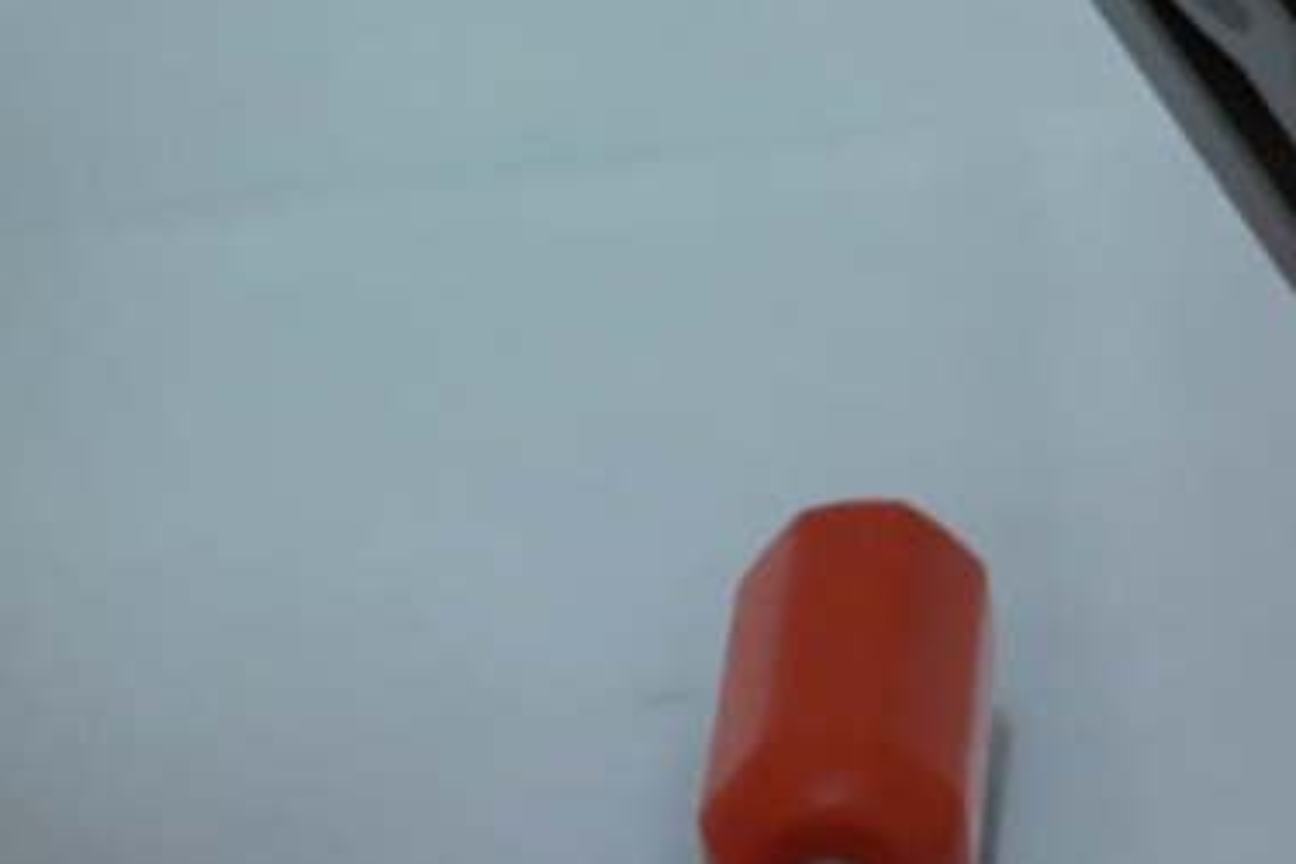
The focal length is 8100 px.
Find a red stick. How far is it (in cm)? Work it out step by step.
Location: (865, 675)
Edge pixels: (712, 731), (988, 757)
Span in the image = √((988 - 712)² + (757 - 731)²) = 277 px
Actual span ≈ 1.9 cm
Depth = focal length × actual span / span in the image = 8100 × 1.9 / 277 = 55.6 cm
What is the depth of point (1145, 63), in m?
0.418
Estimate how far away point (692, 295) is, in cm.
64.9
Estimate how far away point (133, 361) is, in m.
0.649
